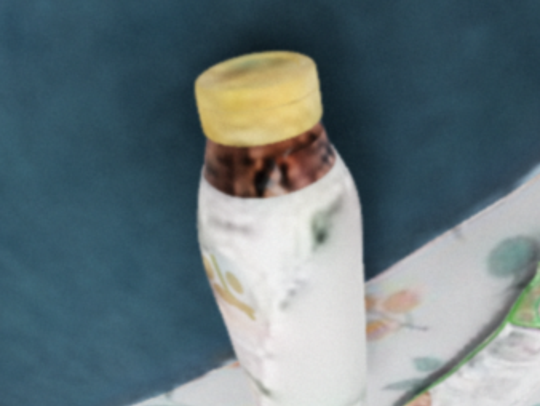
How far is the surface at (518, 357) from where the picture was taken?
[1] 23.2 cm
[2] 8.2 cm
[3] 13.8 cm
[1] 23.2 cm
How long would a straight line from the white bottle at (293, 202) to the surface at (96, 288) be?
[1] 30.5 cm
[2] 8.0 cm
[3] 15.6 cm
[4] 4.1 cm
[3] 15.6 cm
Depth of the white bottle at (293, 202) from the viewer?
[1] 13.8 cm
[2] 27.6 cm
[1] 13.8 cm
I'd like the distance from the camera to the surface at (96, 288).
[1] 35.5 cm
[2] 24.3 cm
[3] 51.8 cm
[2] 24.3 cm
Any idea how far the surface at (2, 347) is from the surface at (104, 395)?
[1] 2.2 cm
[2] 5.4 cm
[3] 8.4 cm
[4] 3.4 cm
[3] 8.4 cm
